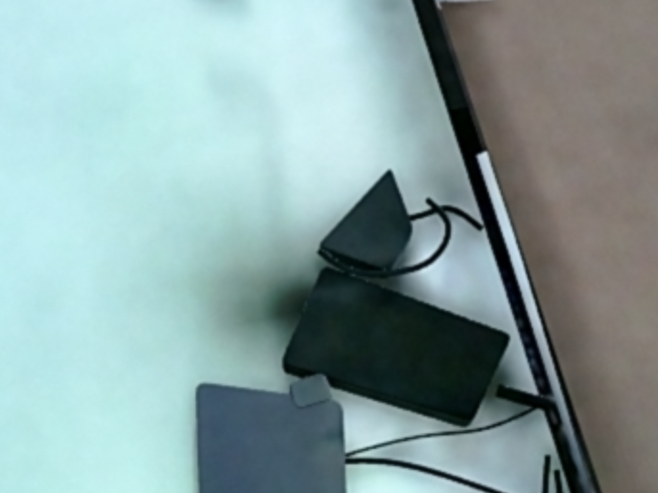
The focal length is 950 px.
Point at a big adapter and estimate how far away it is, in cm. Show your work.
Position in the image: (434, 359)
Edges: (299, 316), (488, 387)
Size in the image = √((488 − 299)² + (387 − 316)²) = 202 px
Actual size ≈ 15.7 cm
Depth = focal length × actual size ÷ size in the image = 950 × 15.7 ÷ 202 = 73.8 cm
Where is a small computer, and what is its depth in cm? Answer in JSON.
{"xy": [250, 480], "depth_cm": 68.2}
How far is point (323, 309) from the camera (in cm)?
75.4
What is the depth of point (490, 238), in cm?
83.4
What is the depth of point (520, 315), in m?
0.801
